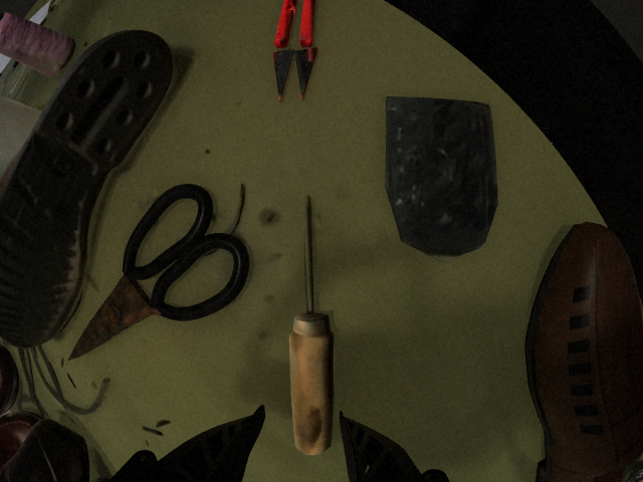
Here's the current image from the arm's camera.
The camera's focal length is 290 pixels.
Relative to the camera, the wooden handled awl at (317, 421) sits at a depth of 13.4 cm.
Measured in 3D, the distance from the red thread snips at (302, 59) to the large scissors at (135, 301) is 18.5 cm.
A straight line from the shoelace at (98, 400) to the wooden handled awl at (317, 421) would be 19.7 cm long.
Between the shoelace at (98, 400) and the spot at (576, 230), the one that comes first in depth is the spot at (576, 230).
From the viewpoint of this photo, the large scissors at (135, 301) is 15.6 cm away.
